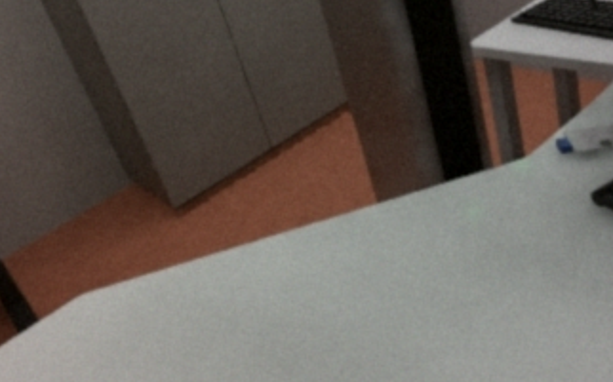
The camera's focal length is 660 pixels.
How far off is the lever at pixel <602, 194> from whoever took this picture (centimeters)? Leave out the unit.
63.9
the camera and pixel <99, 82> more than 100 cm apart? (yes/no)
Yes.
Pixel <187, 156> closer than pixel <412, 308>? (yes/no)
No.
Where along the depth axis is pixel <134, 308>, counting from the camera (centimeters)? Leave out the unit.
72.9
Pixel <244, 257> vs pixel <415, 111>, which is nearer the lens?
pixel <244, 257>
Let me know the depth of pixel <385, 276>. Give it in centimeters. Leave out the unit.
65.6
